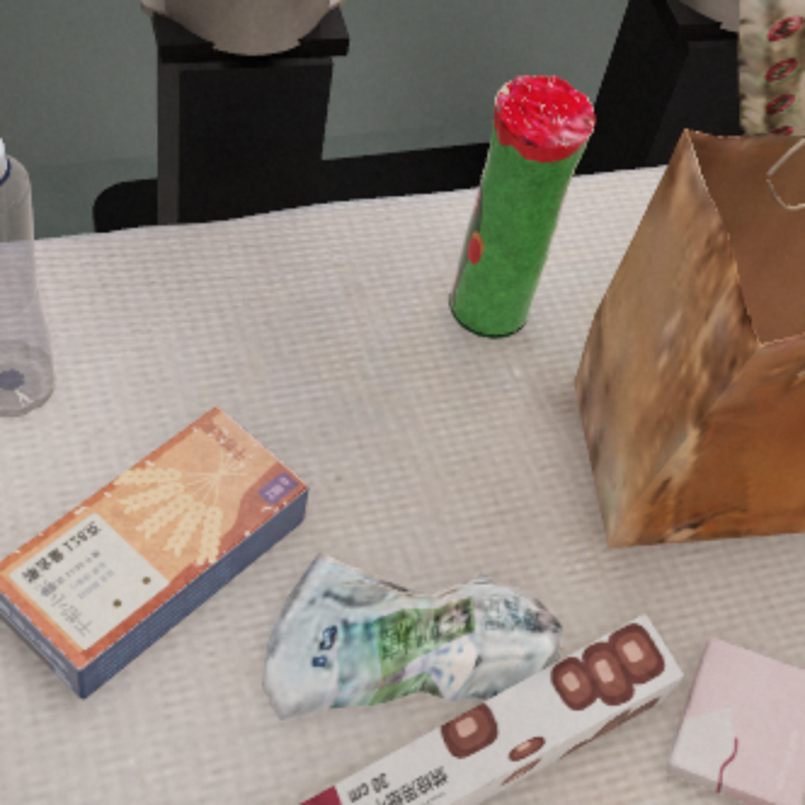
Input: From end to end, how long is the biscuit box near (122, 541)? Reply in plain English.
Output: The length of the biscuit box near (122, 541) is about 8.0 inches.
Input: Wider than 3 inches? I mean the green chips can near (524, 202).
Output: nope
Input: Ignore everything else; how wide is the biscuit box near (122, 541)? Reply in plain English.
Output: The breadth of the biscuit box near (122, 541) is about 4.0 inches.
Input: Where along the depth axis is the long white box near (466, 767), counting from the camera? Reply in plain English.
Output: From where the picture was taken, the long white box near (466, 767) is about 32.9 inches away.
